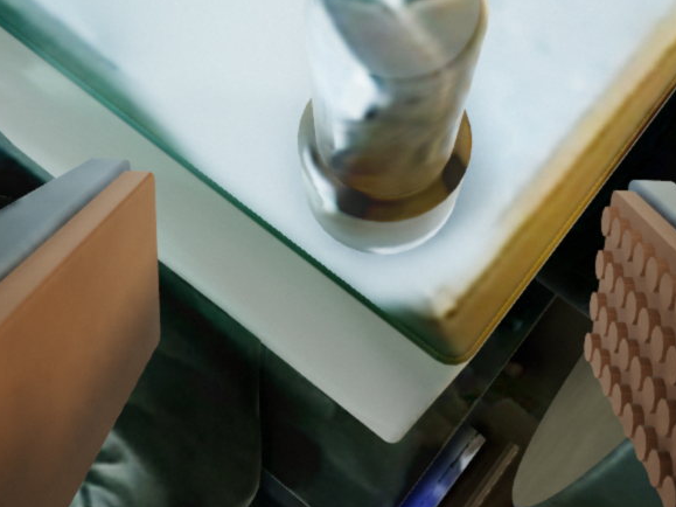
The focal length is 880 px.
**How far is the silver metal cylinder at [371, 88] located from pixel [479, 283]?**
Approximately 64 millimetres.

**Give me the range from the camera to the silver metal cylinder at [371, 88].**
That's 102 millimetres.

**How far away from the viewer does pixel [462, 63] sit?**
103 millimetres from the camera.

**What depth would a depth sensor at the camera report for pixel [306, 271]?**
Approximately 169 millimetres.

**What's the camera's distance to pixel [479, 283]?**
158 millimetres or so.

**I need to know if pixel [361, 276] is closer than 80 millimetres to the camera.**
no

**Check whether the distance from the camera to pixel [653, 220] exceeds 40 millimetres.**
yes

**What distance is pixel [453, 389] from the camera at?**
Estimated at 382 millimetres.

